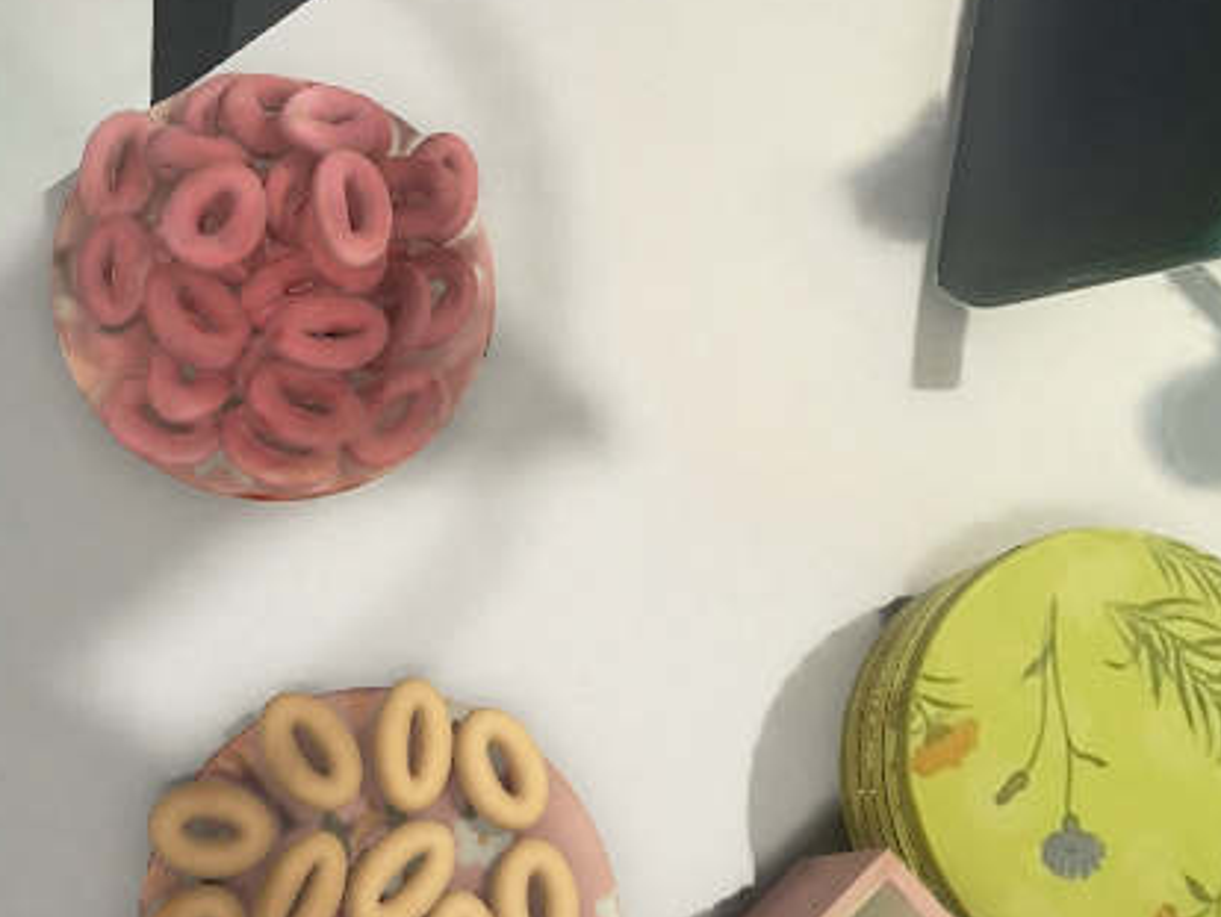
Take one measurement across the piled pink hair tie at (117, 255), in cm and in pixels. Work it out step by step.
Physical span ≈ 2.4 cm
Edges: (98, 321), (130, 215)
Span in pixels = √((130 − 98)² + (321 − 215)²) = 111 px
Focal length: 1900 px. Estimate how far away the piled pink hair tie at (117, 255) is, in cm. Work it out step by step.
Depth = focal length × physical span / span in pixels = 1900 × 2.4 / 111 = 41.1 cm
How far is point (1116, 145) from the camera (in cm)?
41.6
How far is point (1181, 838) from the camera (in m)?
0.384
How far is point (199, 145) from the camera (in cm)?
41.6
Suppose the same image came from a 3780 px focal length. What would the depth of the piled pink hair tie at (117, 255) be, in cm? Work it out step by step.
Depth = focal length × physical span / span in pixels = 3780 × 2.4 / 111 = 81.7 cm
